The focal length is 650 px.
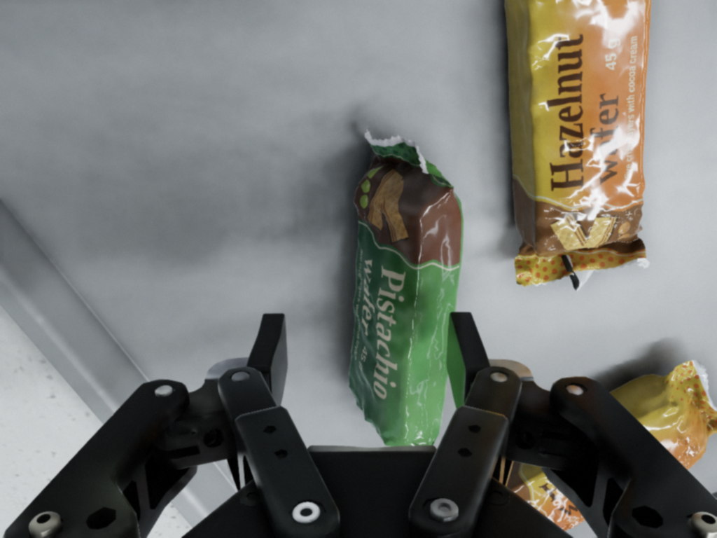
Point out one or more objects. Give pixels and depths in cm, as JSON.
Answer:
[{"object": "green packet", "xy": [430, 249], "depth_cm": 21.8}, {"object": "orange yellow packet", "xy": [581, 212], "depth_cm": 22.5}]

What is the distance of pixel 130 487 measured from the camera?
0.147 meters

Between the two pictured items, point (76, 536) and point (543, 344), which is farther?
point (543, 344)

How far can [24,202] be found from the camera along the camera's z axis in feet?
0.828

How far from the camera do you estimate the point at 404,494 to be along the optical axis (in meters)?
0.133

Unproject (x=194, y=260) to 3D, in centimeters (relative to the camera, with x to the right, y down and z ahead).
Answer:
(-6.7, -0.3, 26.2)

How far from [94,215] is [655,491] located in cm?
21.6

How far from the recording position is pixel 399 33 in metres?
0.227

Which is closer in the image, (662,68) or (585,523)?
(662,68)

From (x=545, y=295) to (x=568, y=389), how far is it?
10.9cm

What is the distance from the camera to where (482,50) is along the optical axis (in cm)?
23.0

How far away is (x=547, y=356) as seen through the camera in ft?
0.921

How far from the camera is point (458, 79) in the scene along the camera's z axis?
0.234m

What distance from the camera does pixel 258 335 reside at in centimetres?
19.7

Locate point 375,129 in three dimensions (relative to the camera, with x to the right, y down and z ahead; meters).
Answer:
(0.006, -0.052, 0.241)

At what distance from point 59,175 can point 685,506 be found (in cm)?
23.1

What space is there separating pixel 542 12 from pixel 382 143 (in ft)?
0.213

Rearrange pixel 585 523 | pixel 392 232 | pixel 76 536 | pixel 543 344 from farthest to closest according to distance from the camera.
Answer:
pixel 585 523
pixel 543 344
pixel 392 232
pixel 76 536
